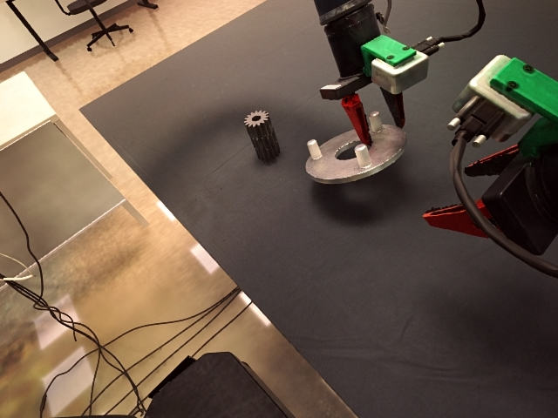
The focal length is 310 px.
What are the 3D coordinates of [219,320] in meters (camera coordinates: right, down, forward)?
(-0.259, 0.485, 1.337)

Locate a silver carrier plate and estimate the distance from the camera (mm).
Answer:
[386, 143], 396 mm

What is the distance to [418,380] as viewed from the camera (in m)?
0.30

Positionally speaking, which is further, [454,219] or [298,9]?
[298,9]

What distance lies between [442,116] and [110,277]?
168.9 centimetres

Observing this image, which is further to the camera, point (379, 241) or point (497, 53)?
point (497, 53)

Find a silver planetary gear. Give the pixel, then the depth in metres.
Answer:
(261, 156), 0.539 metres

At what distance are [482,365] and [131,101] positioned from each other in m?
0.89

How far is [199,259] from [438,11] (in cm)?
135.3

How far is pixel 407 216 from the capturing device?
0.41 m

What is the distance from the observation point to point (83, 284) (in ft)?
5.38

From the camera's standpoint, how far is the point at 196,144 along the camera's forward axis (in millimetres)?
625

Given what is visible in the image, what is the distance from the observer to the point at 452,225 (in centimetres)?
25.2

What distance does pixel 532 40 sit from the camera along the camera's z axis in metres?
0.58

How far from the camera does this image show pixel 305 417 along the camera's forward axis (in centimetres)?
105.1

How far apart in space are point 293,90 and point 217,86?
20.6 cm

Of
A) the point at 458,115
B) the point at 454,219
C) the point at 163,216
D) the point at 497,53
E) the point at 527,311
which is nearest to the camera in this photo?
the point at 458,115

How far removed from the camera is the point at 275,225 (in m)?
0.45

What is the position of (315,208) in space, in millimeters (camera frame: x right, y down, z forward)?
(53, -1, 453)
